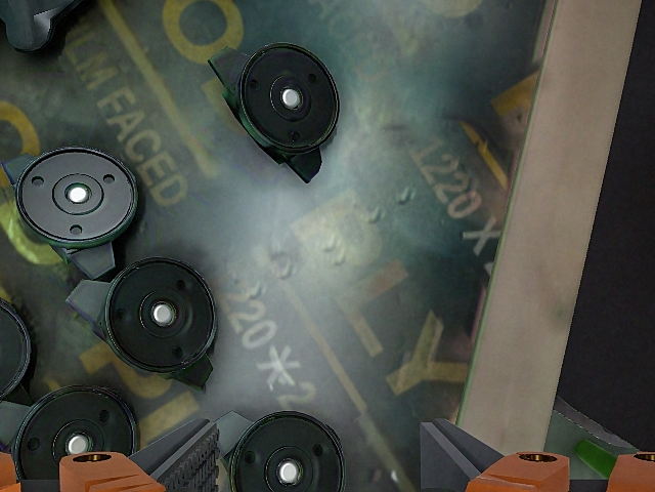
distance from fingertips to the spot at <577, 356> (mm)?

My estimate: 450 millimeters.

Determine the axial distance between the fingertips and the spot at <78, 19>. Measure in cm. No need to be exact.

8 centimeters more.

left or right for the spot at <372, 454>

Right, I think.

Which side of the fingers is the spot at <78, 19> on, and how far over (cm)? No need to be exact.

10 centimeters left, approximately.

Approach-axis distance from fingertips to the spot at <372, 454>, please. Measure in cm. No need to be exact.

It's 8 centimeters.

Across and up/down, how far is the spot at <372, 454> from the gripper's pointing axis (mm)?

You'd move 19 millimeters right and 15 millimeters down.

